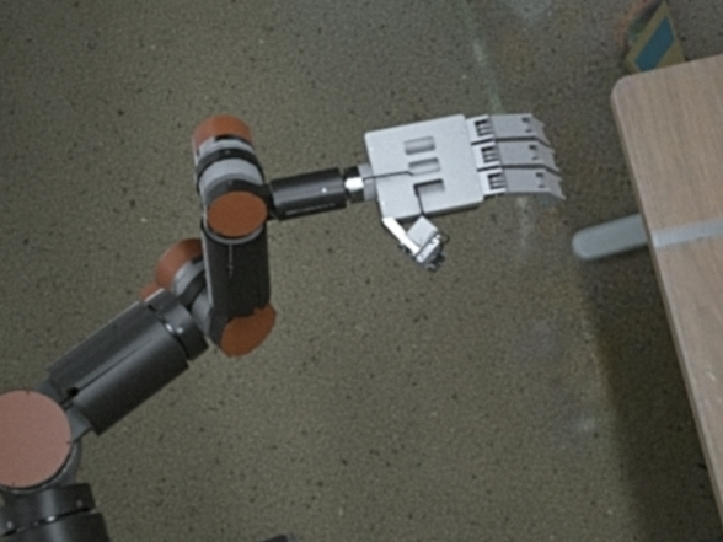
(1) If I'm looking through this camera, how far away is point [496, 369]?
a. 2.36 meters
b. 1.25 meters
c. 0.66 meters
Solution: a
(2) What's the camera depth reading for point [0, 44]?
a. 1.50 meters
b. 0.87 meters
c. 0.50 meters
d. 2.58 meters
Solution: d
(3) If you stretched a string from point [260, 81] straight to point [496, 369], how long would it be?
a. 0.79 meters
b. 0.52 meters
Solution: a
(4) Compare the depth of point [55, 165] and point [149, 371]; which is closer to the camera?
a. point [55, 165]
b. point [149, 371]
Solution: b
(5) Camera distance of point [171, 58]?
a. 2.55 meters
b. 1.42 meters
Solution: a
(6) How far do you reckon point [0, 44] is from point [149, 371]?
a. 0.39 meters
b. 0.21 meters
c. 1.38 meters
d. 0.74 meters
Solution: c
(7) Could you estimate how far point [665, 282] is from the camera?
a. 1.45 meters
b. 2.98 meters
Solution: a
